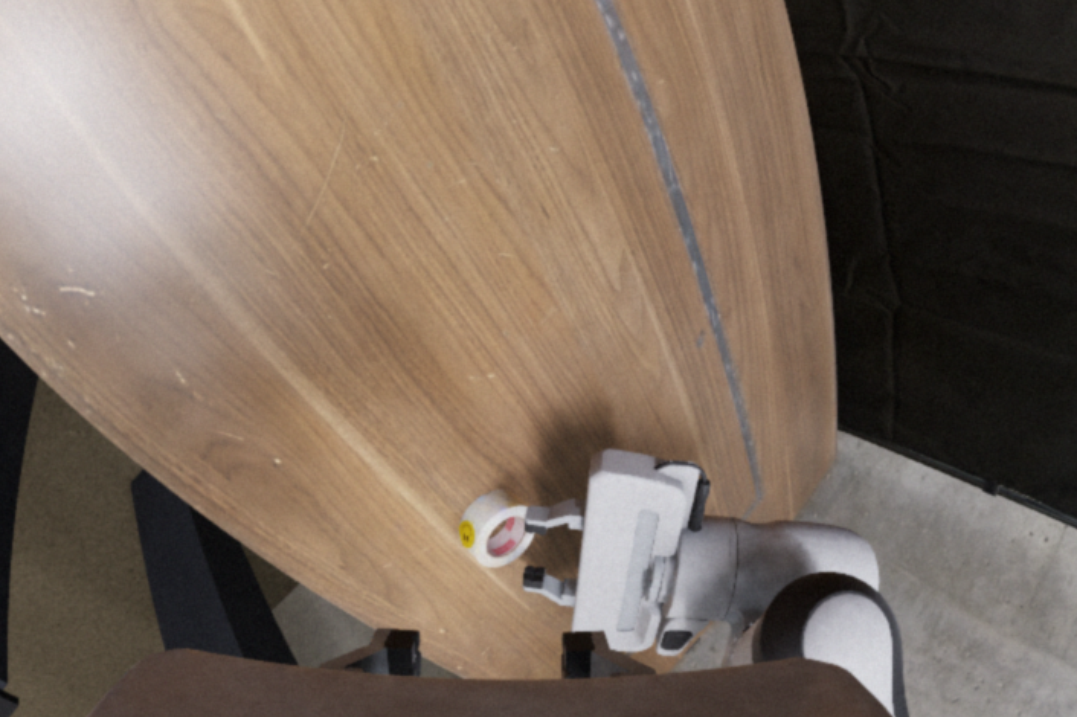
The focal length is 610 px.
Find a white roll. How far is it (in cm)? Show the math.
Pixel: (510, 540)
Endpoints: (471, 553), (523, 501)
Apparent size = sqrt((523 - 471)**2 + (553 - 501)**2) = 74 px
True size ~ 6.4 cm
Distance from the camera = focal length * true size / apparent size = 610 * 6.4 / 74 = 52.8 cm
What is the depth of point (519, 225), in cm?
44.3
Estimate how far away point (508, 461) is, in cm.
52.4
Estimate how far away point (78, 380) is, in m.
0.287
